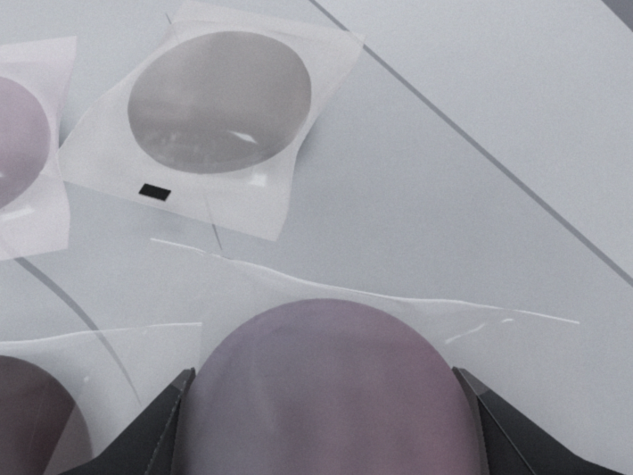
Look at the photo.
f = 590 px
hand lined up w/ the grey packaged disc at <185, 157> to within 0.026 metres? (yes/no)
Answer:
no
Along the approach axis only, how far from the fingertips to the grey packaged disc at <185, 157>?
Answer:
0.048 metres more.
